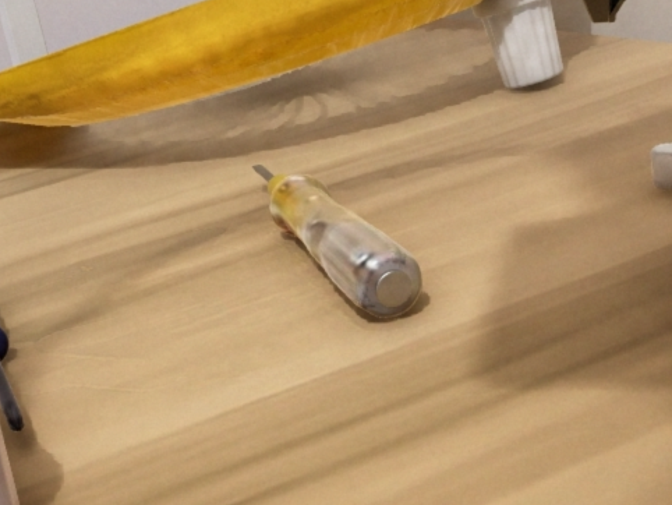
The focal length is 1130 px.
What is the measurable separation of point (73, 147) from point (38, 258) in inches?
5.09

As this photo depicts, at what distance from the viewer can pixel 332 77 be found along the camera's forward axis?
471 mm

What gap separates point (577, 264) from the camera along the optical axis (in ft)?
0.82

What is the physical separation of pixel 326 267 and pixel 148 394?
0.05 metres

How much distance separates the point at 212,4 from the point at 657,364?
18.8 centimetres

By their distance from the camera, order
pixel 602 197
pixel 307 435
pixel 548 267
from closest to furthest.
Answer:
pixel 307 435 → pixel 548 267 → pixel 602 197

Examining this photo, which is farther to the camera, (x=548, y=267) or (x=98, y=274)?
(x=98, y=274)

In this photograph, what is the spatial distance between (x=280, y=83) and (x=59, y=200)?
142 mm

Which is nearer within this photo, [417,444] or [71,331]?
[417,444]

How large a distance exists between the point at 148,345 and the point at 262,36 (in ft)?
0.43

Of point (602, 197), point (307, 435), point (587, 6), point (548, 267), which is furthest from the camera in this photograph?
point (602, 197)

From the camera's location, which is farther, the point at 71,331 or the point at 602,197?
the point at 602,197

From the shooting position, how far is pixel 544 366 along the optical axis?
0.682 feet

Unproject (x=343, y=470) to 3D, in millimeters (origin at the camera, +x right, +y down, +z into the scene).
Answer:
(1, 36, 185)

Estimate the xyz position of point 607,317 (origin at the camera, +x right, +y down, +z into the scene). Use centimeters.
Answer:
(5.2, 1.3, 22.3)

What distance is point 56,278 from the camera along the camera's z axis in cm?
29.6

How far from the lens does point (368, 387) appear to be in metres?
0.21

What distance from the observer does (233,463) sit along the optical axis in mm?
193

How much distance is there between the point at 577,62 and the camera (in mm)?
422

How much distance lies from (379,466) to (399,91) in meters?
0.26

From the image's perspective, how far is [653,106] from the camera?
0.35 metres

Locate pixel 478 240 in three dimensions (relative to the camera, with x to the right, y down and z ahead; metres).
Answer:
(0.034, -0.003, 0.272)

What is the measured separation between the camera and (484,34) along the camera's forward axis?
0.50 metres
